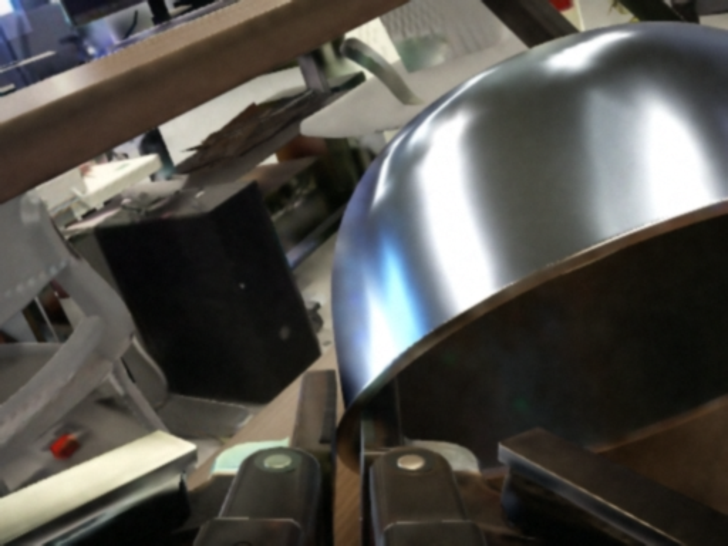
Query: What's the camera's distance to pixel column 7, row 371?
1. 1234 millimetres
2. 2019 millimetres
Result: 1.
Query: Between pixel column 505, row 543 and pixel column 87, row 322, which is nearer the lens?
1. pixel column 87, row 322
2. pixel column 505, row 543
Result: 2.
Query: Determine whether pixel column 485, row 485 or pixel column 444, row 532 is closer to the camera.
1. pixel column 444, row 532
2. pixel column 485, row 485
Result: 1.
Query: Find the depth of pixel column 464, row 186.
1. 66 millimetres
2. 132 millimetres
3. 536 millimetres
4. 267 millimetres
Result: 2.
